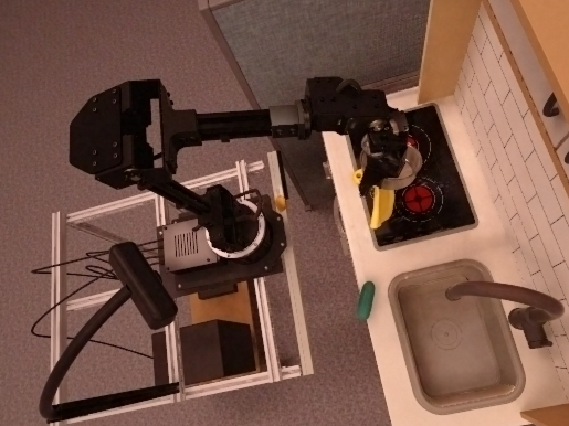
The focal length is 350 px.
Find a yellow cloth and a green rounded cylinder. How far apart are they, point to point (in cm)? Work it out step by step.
Yellow cloth: at (387, 201), depth ≈ 62.9 cm
Green rounded cylinder: at (365, 302), depth ≈ 62.2 cm
Gap across the image ≈ 18.5 cm
Depth gap = 62.9 - 62.2 = 0.7 cm
Total distance = √(gap across the image² + depth gap²) = √(18.5² + 0.7²) = 18.5 cm
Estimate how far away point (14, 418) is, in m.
1.40
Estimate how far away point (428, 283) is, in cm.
69.7
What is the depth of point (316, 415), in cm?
121.4
